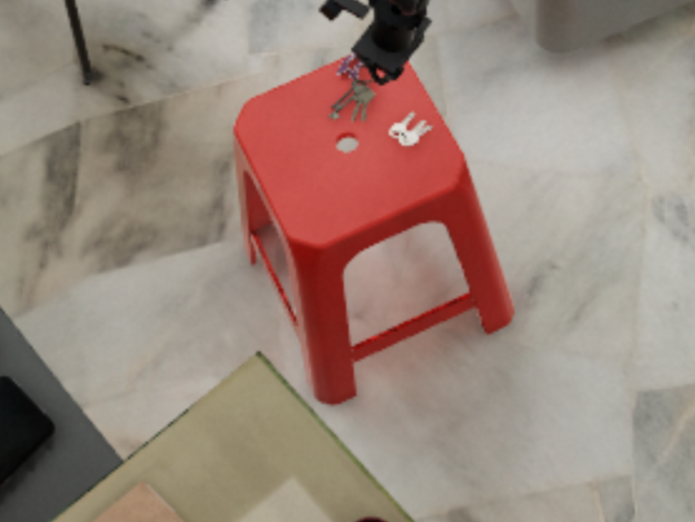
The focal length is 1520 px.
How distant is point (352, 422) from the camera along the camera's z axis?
2475 millimetres

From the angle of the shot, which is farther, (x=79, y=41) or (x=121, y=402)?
(x=79, y=41)

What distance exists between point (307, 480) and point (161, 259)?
121.5cm

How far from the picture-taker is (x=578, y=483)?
239.3 cm

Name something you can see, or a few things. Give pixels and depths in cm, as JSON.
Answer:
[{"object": "red plastic stool", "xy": [309, 222], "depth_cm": 213.9}]

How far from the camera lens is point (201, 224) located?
2.667 m

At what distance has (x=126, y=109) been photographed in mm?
2793

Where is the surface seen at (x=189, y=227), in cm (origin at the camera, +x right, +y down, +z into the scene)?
(-27.7, -5.9, 266.7)

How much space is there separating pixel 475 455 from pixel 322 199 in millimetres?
532

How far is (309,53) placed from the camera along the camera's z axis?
2803 millimetres

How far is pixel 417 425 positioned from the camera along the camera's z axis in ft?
8.075

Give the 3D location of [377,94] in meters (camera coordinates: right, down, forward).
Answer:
(0.044, -0.244, 2.221)

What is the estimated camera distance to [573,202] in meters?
2.608

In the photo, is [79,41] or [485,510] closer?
[485,510]

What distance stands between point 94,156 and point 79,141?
1.83 inches

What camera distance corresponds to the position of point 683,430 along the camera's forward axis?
241.2 cm

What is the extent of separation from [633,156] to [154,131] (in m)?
0.855
